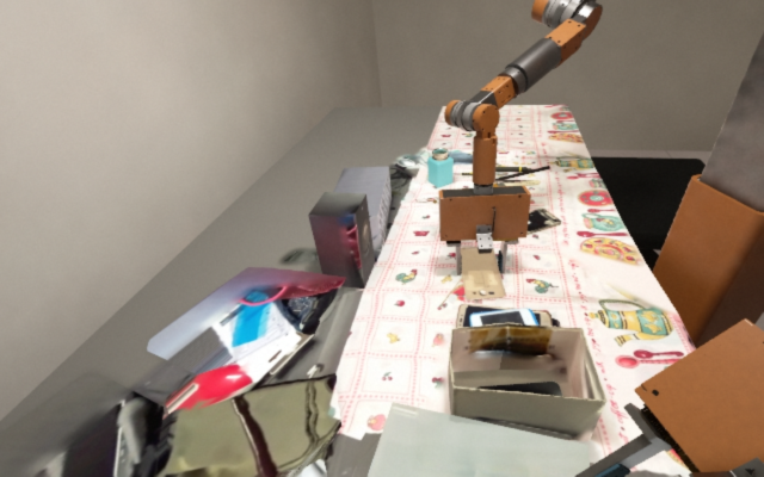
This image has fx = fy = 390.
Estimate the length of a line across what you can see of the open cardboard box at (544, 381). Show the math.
True span ≈ 18.4 cm
Endpoints: (447, 374), (602, 386)
Apparent span = √((602 − 447)² + (386 − 374)²) = 155 px
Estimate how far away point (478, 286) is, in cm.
74.6
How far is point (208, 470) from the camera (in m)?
0.496
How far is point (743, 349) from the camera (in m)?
0.253
